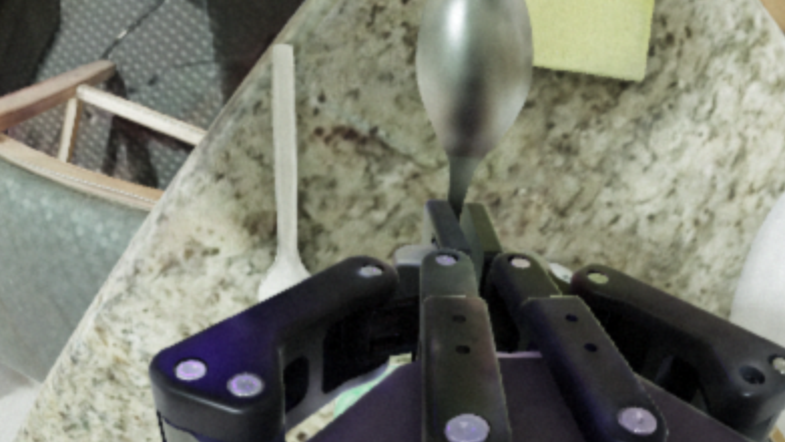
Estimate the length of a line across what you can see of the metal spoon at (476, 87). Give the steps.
True span ≈ 3.0 cm
Edges: (419, 87), (530, 87)
Apparent span = 530 − 419 = 111 px
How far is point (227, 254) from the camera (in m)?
0.32
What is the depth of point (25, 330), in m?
0.76
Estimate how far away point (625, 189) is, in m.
0.28
